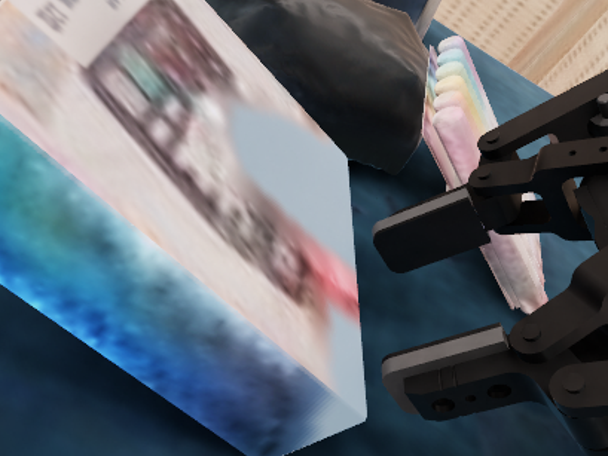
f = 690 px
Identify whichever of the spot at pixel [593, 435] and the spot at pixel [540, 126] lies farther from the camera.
spot at pixel [540, 126]
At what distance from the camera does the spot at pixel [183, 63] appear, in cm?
20.3
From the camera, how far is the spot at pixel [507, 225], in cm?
24.7
